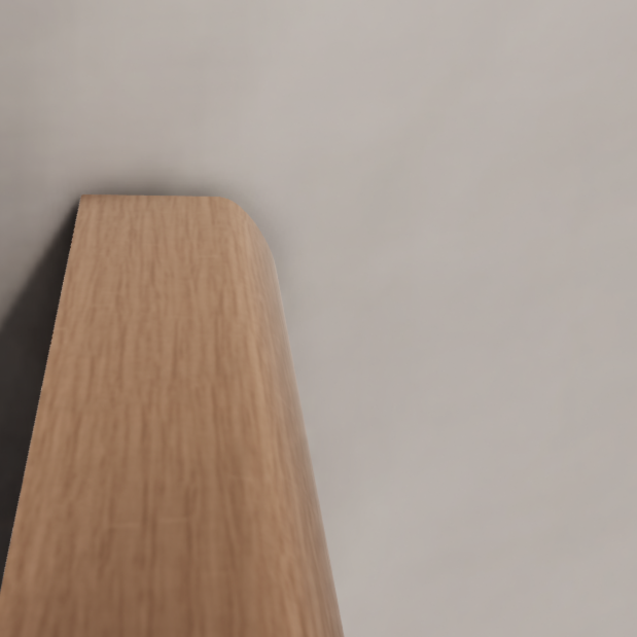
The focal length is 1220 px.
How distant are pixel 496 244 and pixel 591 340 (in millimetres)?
33

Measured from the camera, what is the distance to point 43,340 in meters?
0.182

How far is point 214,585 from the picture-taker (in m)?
0.096

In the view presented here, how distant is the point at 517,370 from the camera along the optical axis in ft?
0.747

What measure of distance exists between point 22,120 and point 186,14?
27 mm

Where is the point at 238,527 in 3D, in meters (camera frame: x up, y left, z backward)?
(-0.018, 0.007, -0.103)

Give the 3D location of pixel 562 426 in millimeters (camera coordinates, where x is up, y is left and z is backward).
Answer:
(-21, -46, -239)

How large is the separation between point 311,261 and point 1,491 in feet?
0.202

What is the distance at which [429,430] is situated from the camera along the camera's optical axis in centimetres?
22.5

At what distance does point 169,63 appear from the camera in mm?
173

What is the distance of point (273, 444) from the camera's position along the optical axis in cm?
11.8

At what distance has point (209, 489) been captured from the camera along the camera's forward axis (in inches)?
4.25

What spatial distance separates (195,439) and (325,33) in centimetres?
8.6

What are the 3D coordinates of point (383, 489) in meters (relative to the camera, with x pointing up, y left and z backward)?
(-0.031, -0.012, -0.226)

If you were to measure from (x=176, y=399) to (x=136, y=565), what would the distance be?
0.027 m

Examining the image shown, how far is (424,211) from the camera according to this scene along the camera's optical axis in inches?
8.00

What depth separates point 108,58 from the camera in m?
0.168
